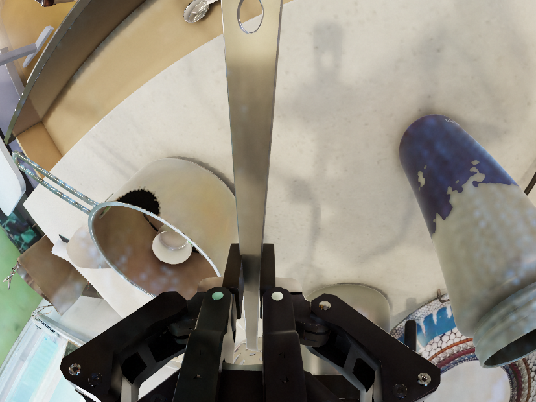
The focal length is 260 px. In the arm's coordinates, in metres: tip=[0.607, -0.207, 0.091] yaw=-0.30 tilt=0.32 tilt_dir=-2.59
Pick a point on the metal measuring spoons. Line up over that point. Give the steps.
Metal measuring spoons: at (198, 6)
Spot straight below the gripper: (287, 148)
Offset right in the image ≈ -0.159 m
Offset up in the image ≈ 0.162 m
Image right, in the arm's axes = (cos(yaw), sin(yaw)) = (cos(-0.30), sin(-0.30)) = (0.955, -0.296)
Image up, in the arm's axes = (-sin(yaw), cos(yaw)) = (0.296, 0.955)
Move = offset right * image right + offset up * image up = -0.159 * (0.955, -0.296) + 0.162 * (0.296, 0.955) = (-0.104, 0.202) m
New position = tip + move = (0.607, -0.207) + (-0.104, 0.202) = (0.503, -0.005) m
Length of the move = sqrt((-0.104)^2 + 0.202^2) = 0.227 m
Lined up before moving (within 0.02 m)? 0.227 >= 0.02, so no
